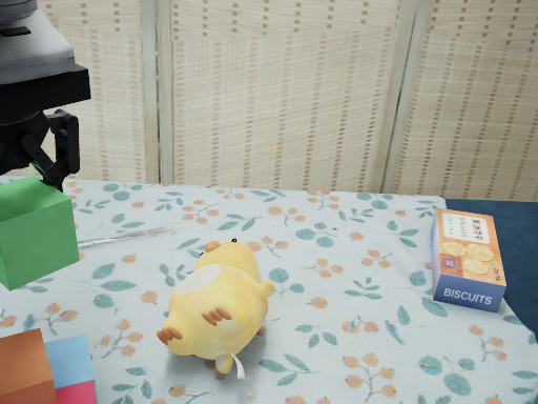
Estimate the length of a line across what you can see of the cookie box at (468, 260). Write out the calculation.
Real size: about 10.1 cm
Edges: (432, 260), (501, 260)
Size in the image = 501 - 432 = 69 px
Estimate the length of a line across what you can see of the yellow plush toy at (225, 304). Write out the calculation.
Real size: about 11.2 cm
Edges: (177, 284), (263, 320)
Size in the image = sqrt((263 - 177)^2 + (320 - 284)^2) = 93 px
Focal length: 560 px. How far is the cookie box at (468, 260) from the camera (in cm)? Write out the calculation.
Depth = focal length * real size / size in the image = 560 * 10.1 / 69 = 82.0 cm
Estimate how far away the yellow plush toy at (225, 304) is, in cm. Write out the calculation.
Depth = focal length * real size / size in the image = 560 * 11.2 / 93 = 67.4 cm
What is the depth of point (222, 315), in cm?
61.9
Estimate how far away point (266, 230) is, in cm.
97.1
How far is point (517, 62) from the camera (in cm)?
124.7
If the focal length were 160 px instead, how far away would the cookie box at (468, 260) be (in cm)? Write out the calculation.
Depth = focal length * real size / size in the image = 160 * 10.1 / 69 = 23.4 cm
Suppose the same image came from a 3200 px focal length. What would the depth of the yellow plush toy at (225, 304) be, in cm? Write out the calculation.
Depth = focal length * real size / size in the image = 3200 * 11.2 / 93 = 385.4 cm
